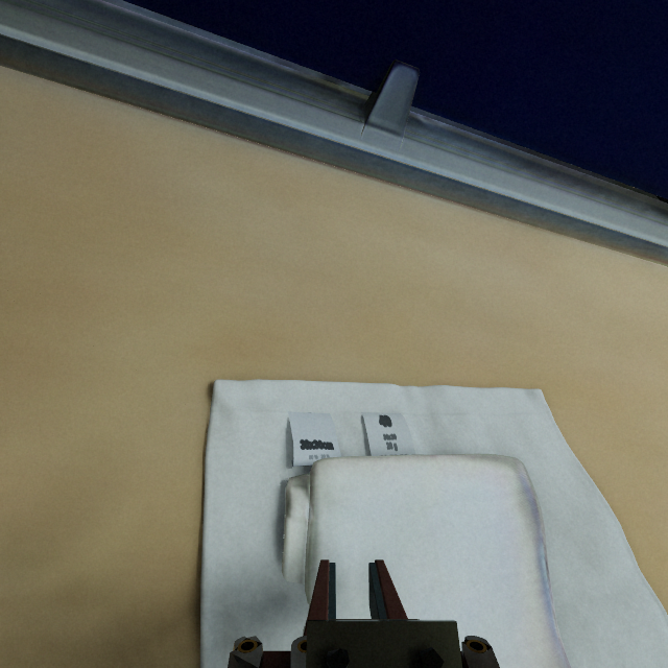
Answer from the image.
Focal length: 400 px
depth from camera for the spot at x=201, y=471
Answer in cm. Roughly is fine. 23
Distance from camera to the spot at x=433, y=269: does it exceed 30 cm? Yes
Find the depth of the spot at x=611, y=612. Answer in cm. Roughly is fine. 25
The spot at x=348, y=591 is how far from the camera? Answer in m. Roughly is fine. 0.21
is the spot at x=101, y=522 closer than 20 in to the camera Yes
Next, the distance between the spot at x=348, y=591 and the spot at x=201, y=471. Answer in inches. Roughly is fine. 4
